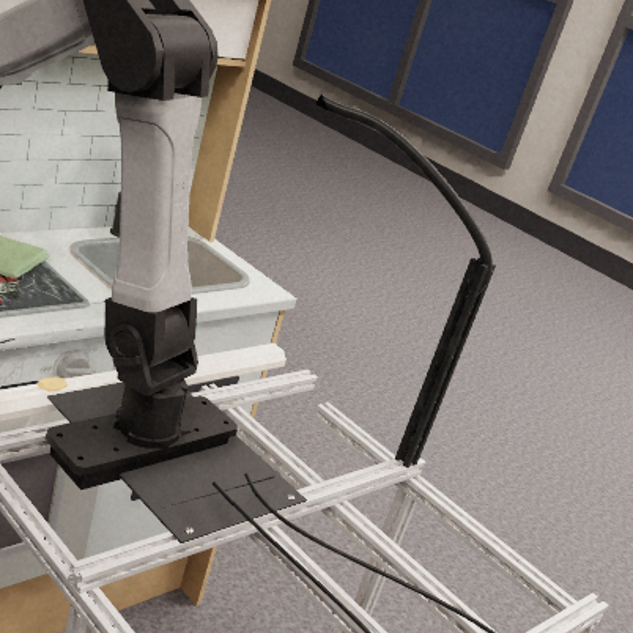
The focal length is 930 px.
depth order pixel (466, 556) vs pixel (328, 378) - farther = pixel (328, 378)
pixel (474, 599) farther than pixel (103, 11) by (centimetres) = 112
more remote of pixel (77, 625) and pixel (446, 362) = pixel (446, 362)
